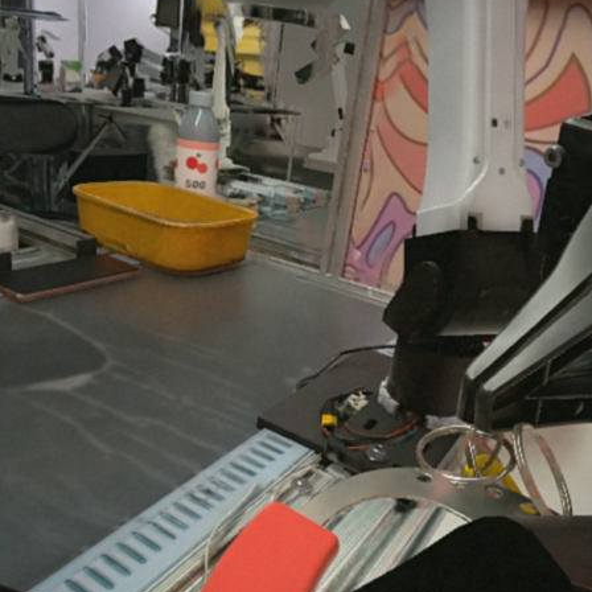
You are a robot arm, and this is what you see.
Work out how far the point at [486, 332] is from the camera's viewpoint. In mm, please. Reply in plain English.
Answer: The distance from the camera to the point at [486, 332] is 403 millimetres.
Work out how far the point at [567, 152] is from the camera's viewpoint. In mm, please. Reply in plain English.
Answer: The distance from the camera to the point at [567, 152] is 188 millimetres.
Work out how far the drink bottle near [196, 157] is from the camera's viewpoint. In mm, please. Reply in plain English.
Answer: The distance from the camera to the drink bottle near [196, 157] is 887 millimetres.
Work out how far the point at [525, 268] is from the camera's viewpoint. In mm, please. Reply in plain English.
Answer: The distance from the camera to the point at [525, 268] is 388 millimetres.
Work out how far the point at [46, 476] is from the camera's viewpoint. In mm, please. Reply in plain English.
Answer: The distance from the camera to the point at [46, 476] is 350 millimetres.
